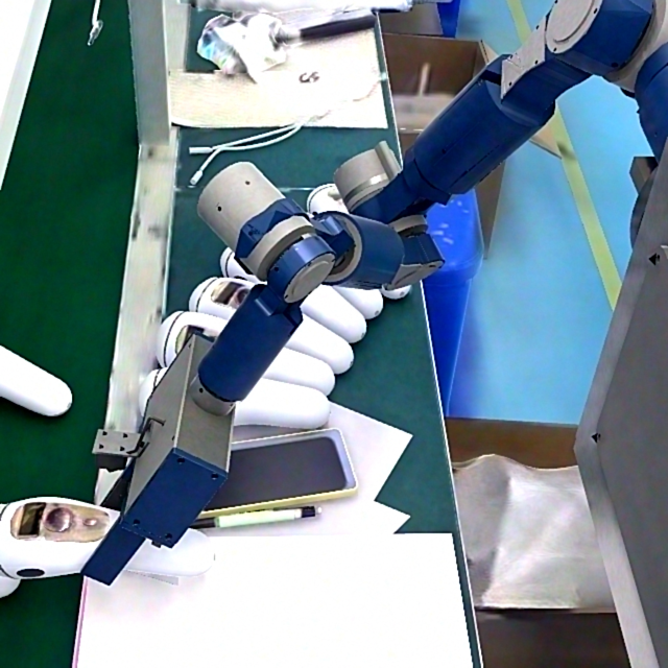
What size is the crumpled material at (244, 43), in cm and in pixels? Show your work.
True size ≈ 11.7 cm
Edge pixels: (198, 45), (277, 42)
Size in the image = √((277 − 198)² + (45 − 42)²) = 79 px
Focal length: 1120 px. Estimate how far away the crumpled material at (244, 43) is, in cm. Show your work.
Distance from the camera = focal length × true size ÷ size in the image = 1120 × 11.7 ÷ 79 = 165.9 cm
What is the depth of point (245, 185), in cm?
78.1
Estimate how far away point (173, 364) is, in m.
0.910
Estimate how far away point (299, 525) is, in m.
1.051
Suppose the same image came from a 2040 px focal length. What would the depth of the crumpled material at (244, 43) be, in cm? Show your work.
Distance from the camera = focal length × true size ÷ size in the image = 2040 × 11.7 ÷ 79 = 302.1 cm
